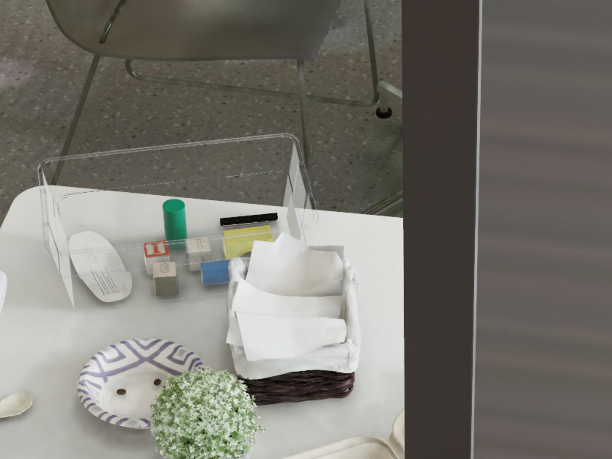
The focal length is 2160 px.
camera to the folded white cloth at 292,341 distance pls 8.0 feet.
What's the depth to the potted plant at 206,415? 7.6 feet.
Estimate depth: the green cylinder at 171,229. 8.9 feet.
How far off is the white napkin at 281,272 from whoever took this picture? 8.4 feet.
Which is the closer of the two, the spot at pixel 23,193 or the spot at pixel 378,112? The spot at pixel 23,193.
Is it the case that the wooden spoon at 23,401 is closer to the camera than the spot at pixel 33,169? Reply YES or NO. YES.
